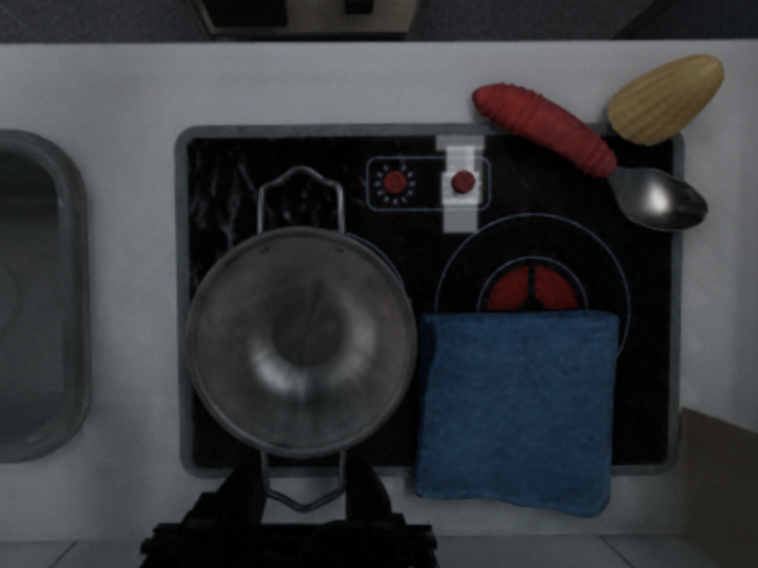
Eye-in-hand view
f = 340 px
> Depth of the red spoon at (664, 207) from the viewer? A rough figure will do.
About 0.18 m.
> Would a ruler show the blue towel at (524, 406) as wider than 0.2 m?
No.
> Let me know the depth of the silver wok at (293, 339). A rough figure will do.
About 0.17 m.
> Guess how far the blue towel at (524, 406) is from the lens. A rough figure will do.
About 0.18 m.
